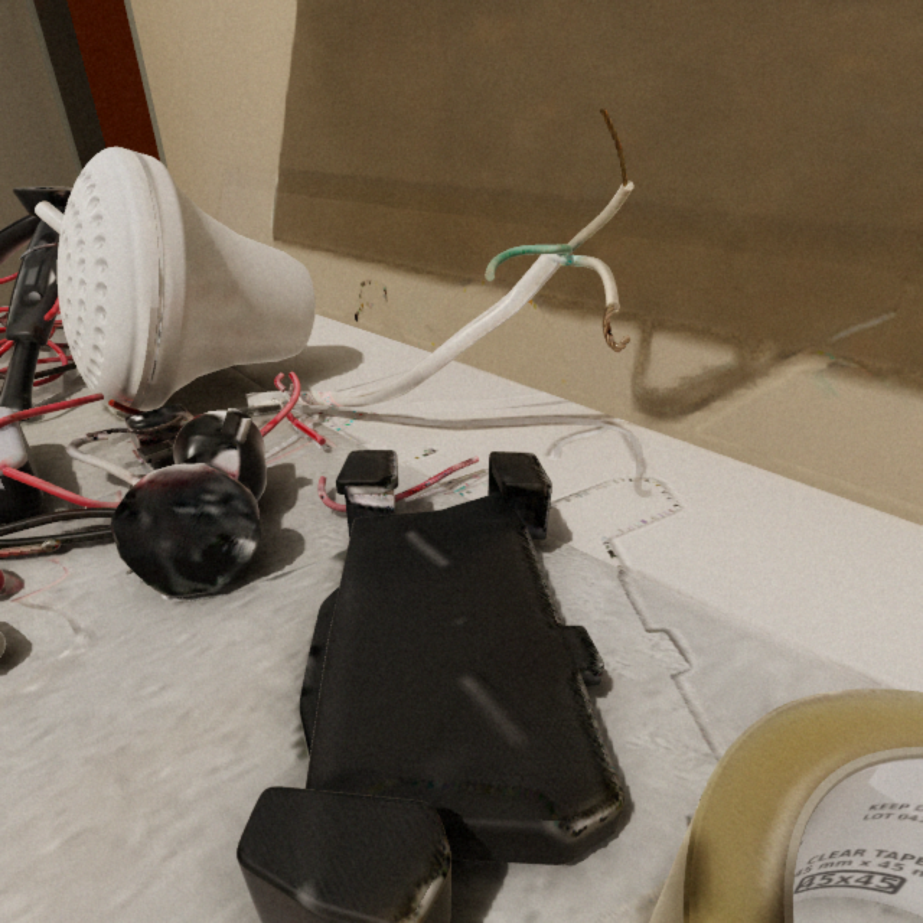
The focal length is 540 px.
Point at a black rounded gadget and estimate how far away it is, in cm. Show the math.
Pixel: (209, 496)
Opposite edges: (160, 468), (256, 550)
Apparent size = √((256 − 160)² + (550 − 468)²) = 126 px
Real size ≈ 3.9 cm
Distance from the camera = focal length × real size ÷ apparent size = 540 × 3.9 ÷ 126 = 16.7 cm
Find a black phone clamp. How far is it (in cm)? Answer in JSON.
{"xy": [489, 767], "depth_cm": 11.1}
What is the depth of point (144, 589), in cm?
18.2
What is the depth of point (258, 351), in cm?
32.0
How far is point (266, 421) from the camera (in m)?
0.30
